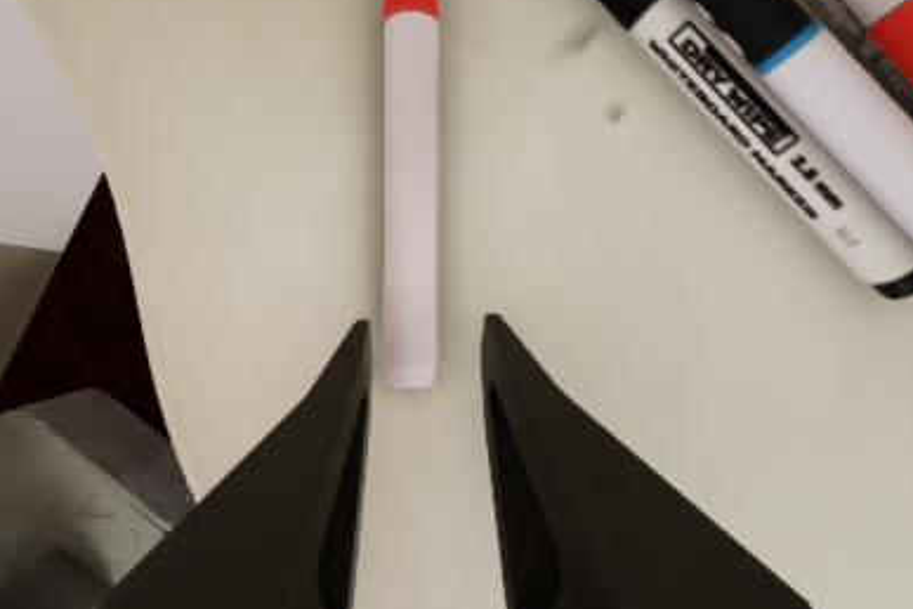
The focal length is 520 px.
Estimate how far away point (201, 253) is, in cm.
15.2
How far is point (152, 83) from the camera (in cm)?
15.3
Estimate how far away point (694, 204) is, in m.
0.153
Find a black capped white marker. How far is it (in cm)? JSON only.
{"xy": [808, 166], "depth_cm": 13.8}
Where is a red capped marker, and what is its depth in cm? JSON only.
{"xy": [402, 286], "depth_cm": 13.7}
